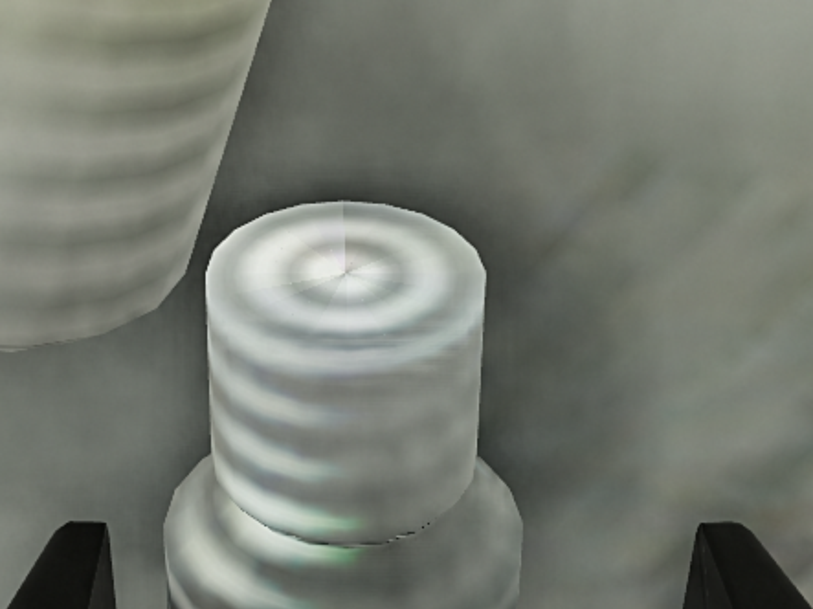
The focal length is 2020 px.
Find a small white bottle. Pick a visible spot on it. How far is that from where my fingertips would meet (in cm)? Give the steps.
Where the fingertips would meet: at (400, 576), depth ≈ 14.0 cm
Small white bottle: at (311, 567), depth ≈ 12.6 cm
Ahead = object depth - fingertip depth = 12.6 - 14.0 = -1.4 cm
Right of the fingertips ≈ -0.6 cm
Down from the fingertips ≈ -0.3 cm
Total distance = √(ahead² + right² + down²) = √((-1.4)² + (-0.6)² + (-0.3)²) = 1.6 cm
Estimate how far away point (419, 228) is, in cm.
12.9
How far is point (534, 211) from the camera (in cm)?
13.6
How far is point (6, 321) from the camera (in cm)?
10.7
